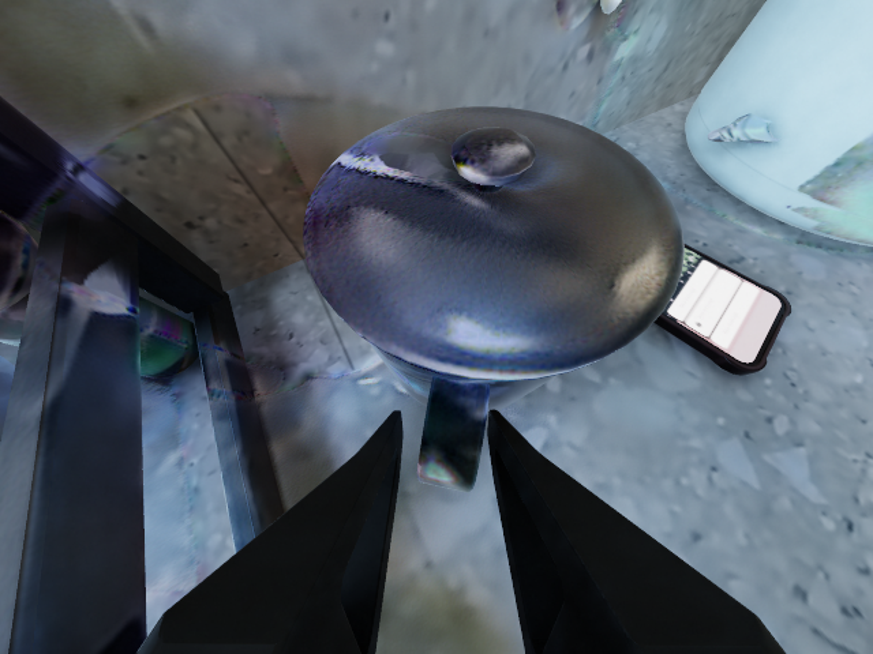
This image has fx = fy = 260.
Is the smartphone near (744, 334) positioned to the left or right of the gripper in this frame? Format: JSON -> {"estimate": "right"}
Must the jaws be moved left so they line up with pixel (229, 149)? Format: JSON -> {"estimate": true}
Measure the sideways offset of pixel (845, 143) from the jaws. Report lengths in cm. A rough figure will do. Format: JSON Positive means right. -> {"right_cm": 28}
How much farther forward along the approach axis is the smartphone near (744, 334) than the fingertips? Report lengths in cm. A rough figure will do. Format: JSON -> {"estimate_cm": 8}
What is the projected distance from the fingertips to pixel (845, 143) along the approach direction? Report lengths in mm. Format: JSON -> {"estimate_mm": 134}
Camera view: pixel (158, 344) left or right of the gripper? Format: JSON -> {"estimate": "left"}
